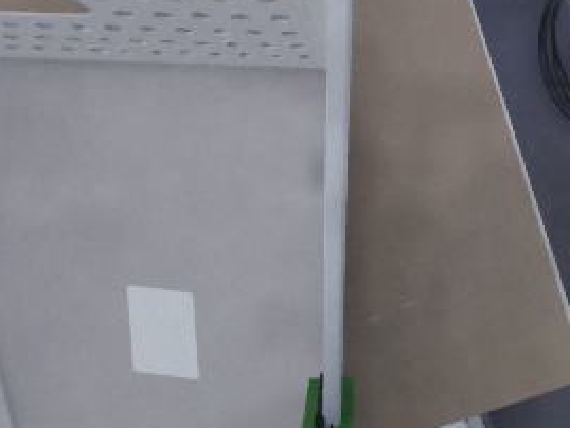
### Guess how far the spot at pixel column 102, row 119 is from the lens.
19.7 centimetres

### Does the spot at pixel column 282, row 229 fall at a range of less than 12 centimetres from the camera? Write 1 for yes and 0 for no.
0

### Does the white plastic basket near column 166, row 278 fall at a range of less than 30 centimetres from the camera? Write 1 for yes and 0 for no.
1

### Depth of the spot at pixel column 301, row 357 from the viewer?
19.3 centimetres

